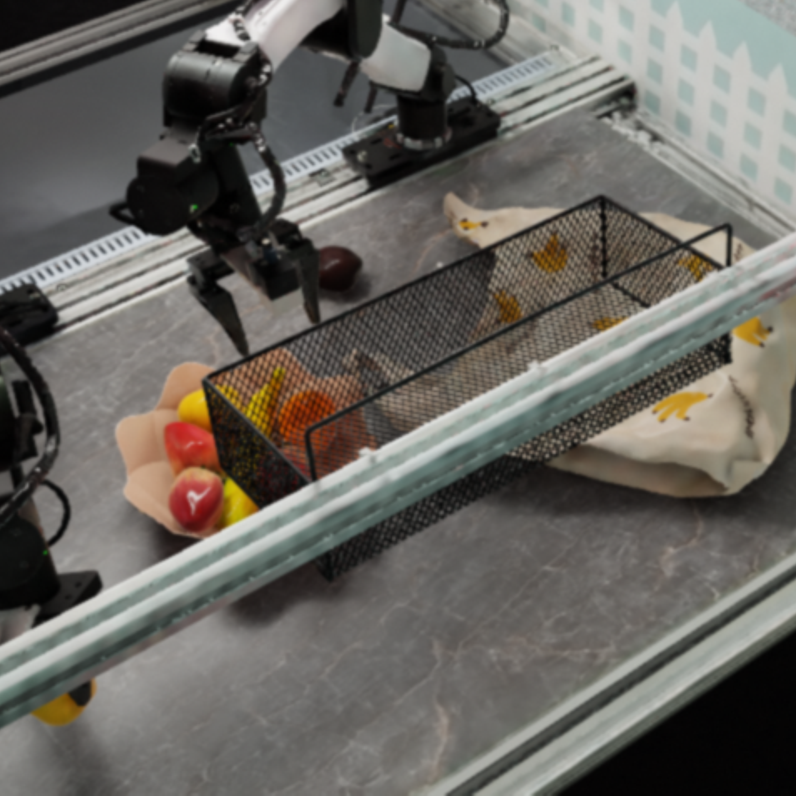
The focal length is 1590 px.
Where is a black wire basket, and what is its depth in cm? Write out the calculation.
Pixel: (244, 483)
Endpoints: (217, 450), (672, 235)
Size in pixels = √((672 - 217)² + (450 - 235)²) = 503 px
Real size ≈ 38.0 cm
Depth = focal length · real size / size in pixels = 1590 · 38.0 / 503 = 120.1 cm
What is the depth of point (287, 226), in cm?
149.4
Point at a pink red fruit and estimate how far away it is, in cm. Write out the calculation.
Pixel: (206, 504)
Endpoints: (168, 498), (223, 498)
Size in pixels = 223 - 168 = 55 px
Real size ≈ 5.2 cm
Depth = focal length · real size / size in pixels = 1590 · 5.2 / 55 = 150.3 cm
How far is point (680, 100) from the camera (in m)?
2.040
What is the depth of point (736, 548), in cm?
150.1
